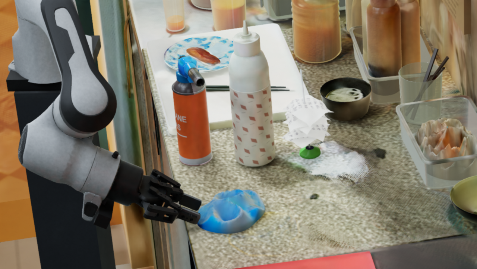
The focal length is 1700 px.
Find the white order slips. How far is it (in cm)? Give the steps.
Pixel: (310, 127)
Edge pixels: (285, 106), (329, 125)
Span in pixels = sqrt((329 - 285)**2 + (125 - 106)**2) = 48 px
Real span ~ 9.0 cm
Distance = focal length * real span / span in pixels = 1700 * 9.0 / 48 = 318.8 cm
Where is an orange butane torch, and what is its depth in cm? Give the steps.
Pixel: (190, 149)
Edge pixels: (174, 112), (207, 109)
Span in pixels = sqrt((207 - 174)**2 + (112 - 109)**2) = 33 px
Real span ~ 6.3 cm
Distance = focal length * real span / span in pixels = 1700 * 6.3 / 33 = 324.5 cm
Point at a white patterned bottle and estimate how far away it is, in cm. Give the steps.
Pixel: (249, 89)
Edge pixels: (231, 110), (272, 107)
Span in pixels = sqrt((272 - 231)**2 + (110 - 107)**2) = 41 px
Real span ~ 7.7 cm
Distance = focal length * real span / span in pixels = 1700 * 7.7 / 41 = 319.3 cm
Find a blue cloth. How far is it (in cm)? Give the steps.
Pixel: (227, 215)
Edge pixels: (198, 211), (264, 211)
Span in pixels = 264 - 198 = 66 px
Real span ~ 12.2 cm
Distance = focal length * real span / span in pixels = 1700 * 12.2 / 66 = 314.2 cm
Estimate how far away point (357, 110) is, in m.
3.38
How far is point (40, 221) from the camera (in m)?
3.81
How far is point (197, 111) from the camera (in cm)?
323.4
